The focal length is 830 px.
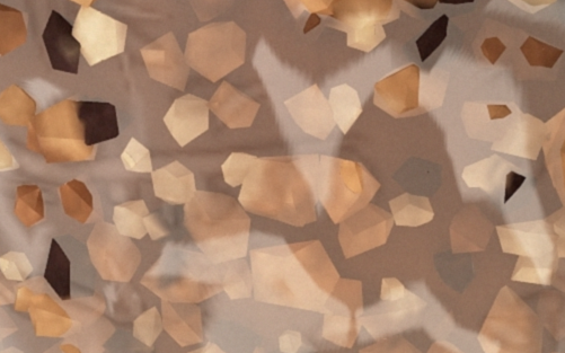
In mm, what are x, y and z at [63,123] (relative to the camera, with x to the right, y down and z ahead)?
(-19, -5, 72)

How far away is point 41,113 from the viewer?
73 mm

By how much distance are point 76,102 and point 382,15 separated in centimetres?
2.7

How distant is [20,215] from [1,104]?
11mm

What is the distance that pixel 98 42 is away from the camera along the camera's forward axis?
6.9 cm

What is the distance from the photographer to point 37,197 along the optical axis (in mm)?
76

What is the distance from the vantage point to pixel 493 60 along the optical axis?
66 millimetres

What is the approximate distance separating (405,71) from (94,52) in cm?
2.6

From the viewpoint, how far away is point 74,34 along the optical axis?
7.0 centimetres

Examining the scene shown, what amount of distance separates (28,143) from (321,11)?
0.094 ft

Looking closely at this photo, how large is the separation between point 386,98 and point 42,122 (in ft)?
0.097

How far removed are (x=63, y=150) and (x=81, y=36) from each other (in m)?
0.010

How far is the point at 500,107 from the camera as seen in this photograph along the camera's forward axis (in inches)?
2.62

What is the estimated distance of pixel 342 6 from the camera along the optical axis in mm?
66

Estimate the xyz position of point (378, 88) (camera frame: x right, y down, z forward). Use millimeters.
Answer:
(8, -7, 67)

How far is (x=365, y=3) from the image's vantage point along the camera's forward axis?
66 mm

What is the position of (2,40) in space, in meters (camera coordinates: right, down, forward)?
(-0.023, -0.011, 0.071)

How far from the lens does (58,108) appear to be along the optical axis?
7.2cm
